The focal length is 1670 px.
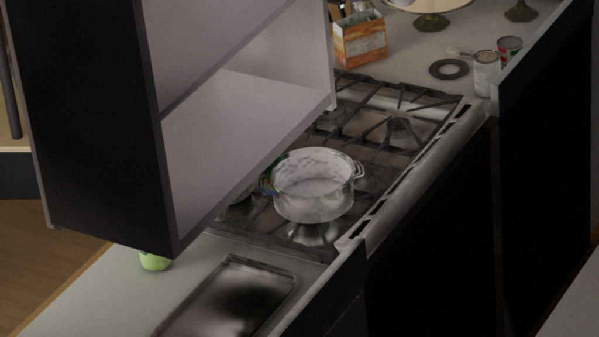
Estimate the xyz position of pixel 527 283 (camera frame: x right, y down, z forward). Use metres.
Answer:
(0.692, 0.348, 5.045)

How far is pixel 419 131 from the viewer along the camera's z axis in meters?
4.568

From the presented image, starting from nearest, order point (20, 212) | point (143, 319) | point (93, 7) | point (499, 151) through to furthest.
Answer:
point (93, 7) < point (143, 319) < point (499, 151) < point (20, 212)

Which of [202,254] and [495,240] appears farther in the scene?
[495,240]

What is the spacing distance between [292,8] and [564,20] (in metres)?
1.457

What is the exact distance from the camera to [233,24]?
131.35 inches

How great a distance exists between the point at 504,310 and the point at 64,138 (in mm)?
2065

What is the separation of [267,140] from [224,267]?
64.1 centimetres

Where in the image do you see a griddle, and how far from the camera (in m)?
[237, 290], 3.985 m

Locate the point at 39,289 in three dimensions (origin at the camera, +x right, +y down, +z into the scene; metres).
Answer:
(-0.872, 0.405, 5.583)

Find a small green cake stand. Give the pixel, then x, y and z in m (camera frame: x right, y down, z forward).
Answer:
[513, 14], at (0.639, -0.459, 4.978)

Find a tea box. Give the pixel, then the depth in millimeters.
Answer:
(355, 52), 4803 millimeters

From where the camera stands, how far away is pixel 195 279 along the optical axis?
4.045 metres

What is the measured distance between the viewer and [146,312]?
395.7 cm

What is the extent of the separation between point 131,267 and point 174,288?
0.146 metres

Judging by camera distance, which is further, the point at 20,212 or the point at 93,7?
the point at 20,212

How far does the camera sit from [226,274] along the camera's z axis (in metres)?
4.041

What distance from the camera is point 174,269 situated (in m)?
4.089

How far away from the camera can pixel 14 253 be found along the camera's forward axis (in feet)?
18.931

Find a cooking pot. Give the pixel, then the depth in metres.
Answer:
(322,198), 4.073 metres

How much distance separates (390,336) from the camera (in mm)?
4279
